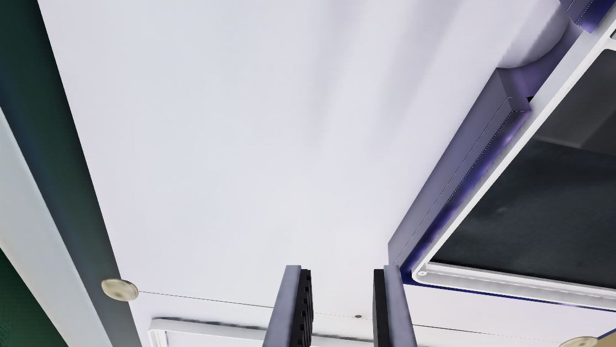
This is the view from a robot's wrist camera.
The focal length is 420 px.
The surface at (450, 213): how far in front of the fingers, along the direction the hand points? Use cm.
5.0 cm along the approach axis.
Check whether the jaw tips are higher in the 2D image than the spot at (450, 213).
No.
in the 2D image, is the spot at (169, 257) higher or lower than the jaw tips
In the 2D image, the spot at (169, 257) appears higher than the jaw tips.
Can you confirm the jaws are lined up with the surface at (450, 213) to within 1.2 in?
no
